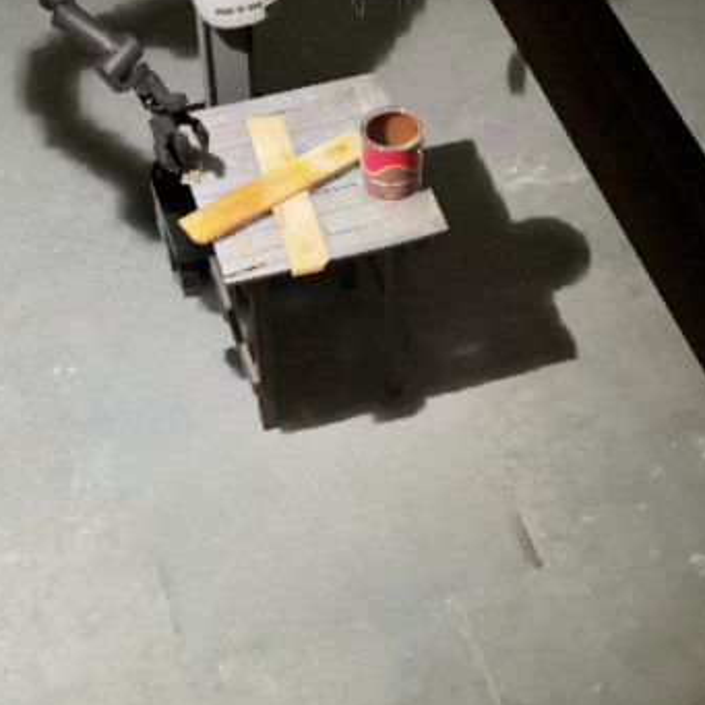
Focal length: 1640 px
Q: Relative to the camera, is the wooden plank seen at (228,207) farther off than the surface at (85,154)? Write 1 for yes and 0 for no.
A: 0
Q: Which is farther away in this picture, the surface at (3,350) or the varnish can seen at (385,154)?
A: The surface at (3,350)
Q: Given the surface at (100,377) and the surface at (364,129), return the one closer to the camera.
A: The surface at (364,129)
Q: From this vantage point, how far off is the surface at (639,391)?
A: Approximately 16.4 feet
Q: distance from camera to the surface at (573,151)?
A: Approximately 18.4 feet
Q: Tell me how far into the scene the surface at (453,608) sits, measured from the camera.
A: Approximately 14.9 feet
